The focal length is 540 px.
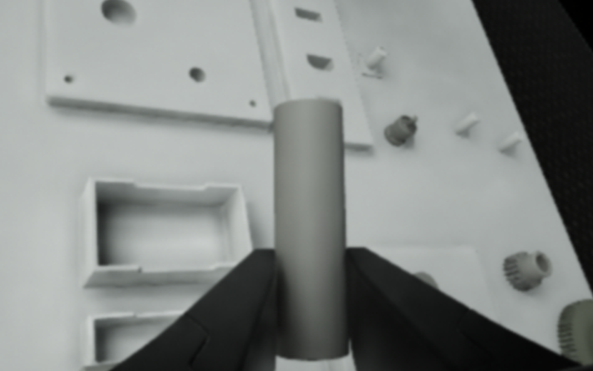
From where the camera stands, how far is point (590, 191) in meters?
0.43

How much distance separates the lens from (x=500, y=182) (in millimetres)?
370

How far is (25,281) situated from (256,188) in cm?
11.2

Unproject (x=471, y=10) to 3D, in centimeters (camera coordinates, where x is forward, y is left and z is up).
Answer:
(45.7, -14.9, 14.8)

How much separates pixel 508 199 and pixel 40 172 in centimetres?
28.7

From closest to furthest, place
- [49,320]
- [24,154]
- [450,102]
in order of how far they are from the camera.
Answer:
[49,320] → [24,154] → [450,102]

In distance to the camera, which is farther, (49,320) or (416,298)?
(49,320)

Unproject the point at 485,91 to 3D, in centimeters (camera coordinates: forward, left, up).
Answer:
(41.2, -14.4, 7.2)

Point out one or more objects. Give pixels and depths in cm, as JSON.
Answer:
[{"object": "small stepped cylinder", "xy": [400, 126], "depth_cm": 32.3}, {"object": "small grey gear", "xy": [520, 268], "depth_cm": 32.5}, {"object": "long cylinder", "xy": [318, 328], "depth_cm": 10.0}]

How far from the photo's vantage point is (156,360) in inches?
2.41

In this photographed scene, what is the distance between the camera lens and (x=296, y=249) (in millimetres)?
103

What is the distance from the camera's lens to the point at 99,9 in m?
0.26

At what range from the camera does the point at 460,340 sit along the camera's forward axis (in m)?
0.07

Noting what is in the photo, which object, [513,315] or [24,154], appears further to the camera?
[513,315]

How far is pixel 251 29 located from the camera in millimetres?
308

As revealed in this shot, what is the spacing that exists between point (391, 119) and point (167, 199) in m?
0.17

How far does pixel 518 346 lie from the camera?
0.212ft

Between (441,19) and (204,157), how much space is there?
0.26 m
